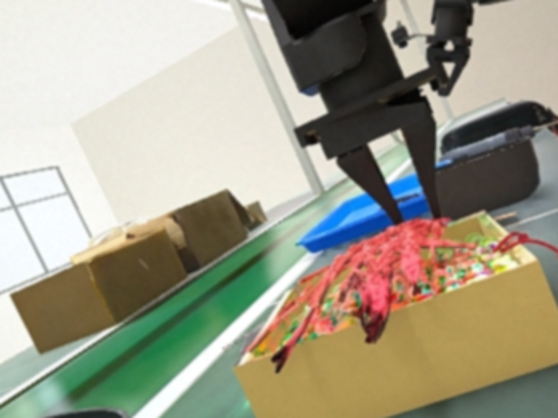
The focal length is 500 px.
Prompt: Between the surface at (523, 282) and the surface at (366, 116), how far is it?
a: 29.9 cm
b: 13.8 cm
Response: b

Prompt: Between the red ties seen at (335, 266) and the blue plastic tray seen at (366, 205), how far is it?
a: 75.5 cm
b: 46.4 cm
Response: a

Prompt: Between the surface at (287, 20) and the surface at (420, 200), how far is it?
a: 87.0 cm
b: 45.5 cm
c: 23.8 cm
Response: b

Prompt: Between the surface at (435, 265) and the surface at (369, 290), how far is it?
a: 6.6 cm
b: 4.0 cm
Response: a

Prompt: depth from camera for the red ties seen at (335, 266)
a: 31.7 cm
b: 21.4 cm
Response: a

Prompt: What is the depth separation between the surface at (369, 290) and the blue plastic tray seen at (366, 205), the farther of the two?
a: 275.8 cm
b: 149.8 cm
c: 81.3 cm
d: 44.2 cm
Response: c

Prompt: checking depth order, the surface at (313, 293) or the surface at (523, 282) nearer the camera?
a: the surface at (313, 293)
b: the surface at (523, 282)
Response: b

